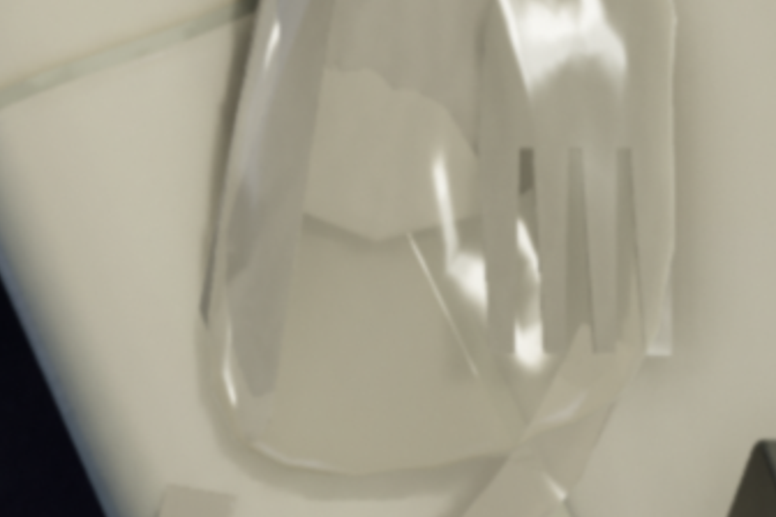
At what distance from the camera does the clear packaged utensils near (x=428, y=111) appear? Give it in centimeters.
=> 13.5
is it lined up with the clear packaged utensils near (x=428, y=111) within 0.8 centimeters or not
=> No.
